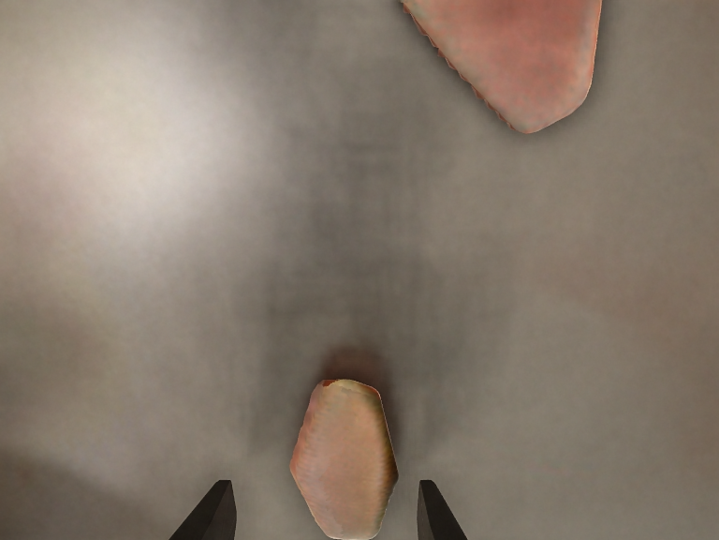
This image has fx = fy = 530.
Could you estimate how far the small meat trimming at pixel (352, 479) is from the camera?
[A] 91 millimetres
[B] 65 millimetres
[C] 128 millimetres
[C]
In this photo, does the point at (686, 202) lie less than 60 millimetres from the point the shot was taken from?
[A] Yes
[B] No
[B]
is the point at (55, 511) closer than 83 millimetres to the camera
[A] Yes
[B] No
[B]
How far from the camera would you say the point at (117, 234) is?
[A] 198 millimetres
[B] 106 millimetres
[B]
What distance is the point at (600, 328) from the camera at?
[A] 117 millimetres
[B] 57 millimetres
[C] 14 millimetres
[D] 28 millimetres
[A]
what is distance of the point at (511, 103) to the camera
[A] 90 millimetres
[B] 162 millimetres
[C] 50 millimetres
[A]
Which is further into the scene, the point at (27, 530) or the point at (407, 6)?
[A] the point at (27, 530)
[B] the point at (407, 6)
[A]
